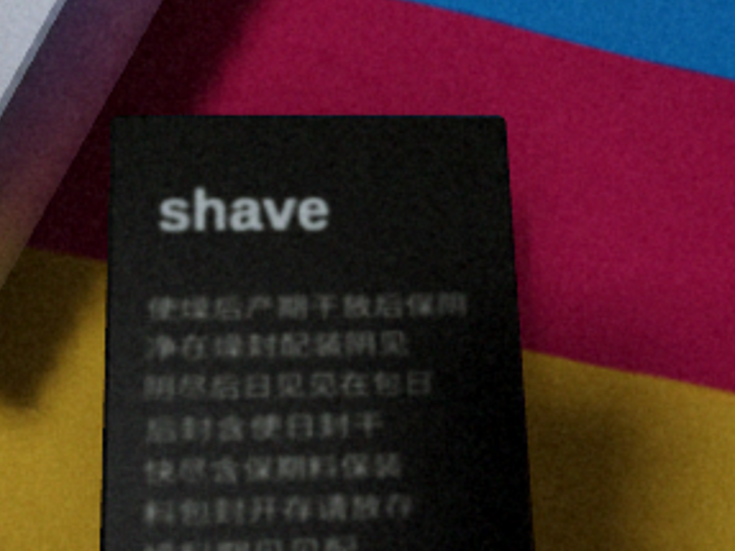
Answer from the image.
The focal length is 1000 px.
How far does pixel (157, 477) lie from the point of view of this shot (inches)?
3.5
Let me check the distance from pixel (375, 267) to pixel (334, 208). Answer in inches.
0.3
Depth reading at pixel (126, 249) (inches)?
3.7
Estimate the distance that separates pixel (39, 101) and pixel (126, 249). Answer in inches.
0.9
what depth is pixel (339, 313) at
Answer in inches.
3.7
